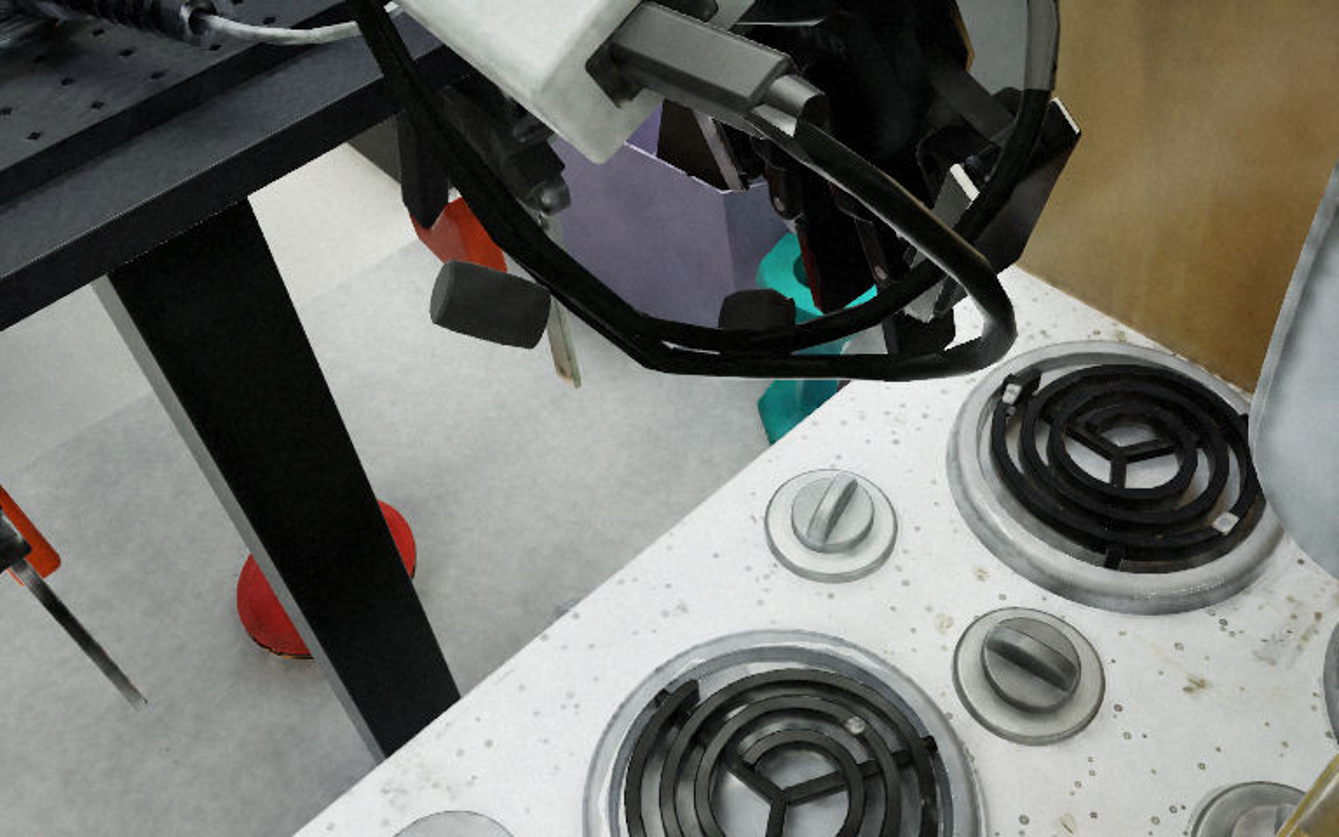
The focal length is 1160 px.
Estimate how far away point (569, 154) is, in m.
1.25
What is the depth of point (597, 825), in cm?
38.5
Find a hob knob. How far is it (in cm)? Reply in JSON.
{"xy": [848, 518], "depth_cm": 46.0}
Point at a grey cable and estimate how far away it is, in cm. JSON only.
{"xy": [278, 35], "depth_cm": 42.2}
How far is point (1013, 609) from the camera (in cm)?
43.6
